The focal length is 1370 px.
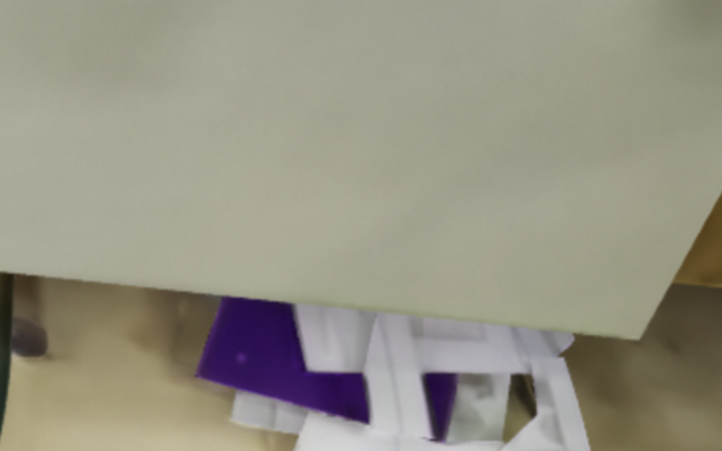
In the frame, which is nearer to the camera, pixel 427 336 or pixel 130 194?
pixel 130 194

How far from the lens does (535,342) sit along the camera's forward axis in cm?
51.6

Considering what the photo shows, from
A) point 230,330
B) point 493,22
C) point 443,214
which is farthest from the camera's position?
point 230,330

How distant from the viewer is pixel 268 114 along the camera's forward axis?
0.279m

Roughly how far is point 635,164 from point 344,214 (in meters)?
0.068

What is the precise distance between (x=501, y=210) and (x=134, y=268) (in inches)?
3.24

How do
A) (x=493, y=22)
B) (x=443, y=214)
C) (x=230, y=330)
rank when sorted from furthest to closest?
1. (x=230, y=330)
2. (x=443, y=214)
3. (x=493, y=22)

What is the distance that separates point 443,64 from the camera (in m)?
0.282

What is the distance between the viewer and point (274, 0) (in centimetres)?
26.4

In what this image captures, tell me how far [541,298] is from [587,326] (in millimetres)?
18

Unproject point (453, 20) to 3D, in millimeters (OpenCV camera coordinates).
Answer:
(19, -41, 276)

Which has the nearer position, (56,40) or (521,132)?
(56,40)

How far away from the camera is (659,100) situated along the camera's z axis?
0.990 feet

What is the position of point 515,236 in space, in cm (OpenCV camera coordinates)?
(3.6, 0.3, 31.5)

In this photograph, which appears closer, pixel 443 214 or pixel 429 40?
pixel 429 40

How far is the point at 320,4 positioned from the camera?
0.267 metres

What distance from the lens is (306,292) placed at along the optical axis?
1.017 feet

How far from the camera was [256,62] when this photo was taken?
0.271 m

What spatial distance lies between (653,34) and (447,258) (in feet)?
0.225

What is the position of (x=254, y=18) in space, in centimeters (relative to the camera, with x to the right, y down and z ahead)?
(-2.1, -4.0, 26.5)

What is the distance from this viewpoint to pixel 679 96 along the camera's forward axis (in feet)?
0.992

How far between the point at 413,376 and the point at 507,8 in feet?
0.735
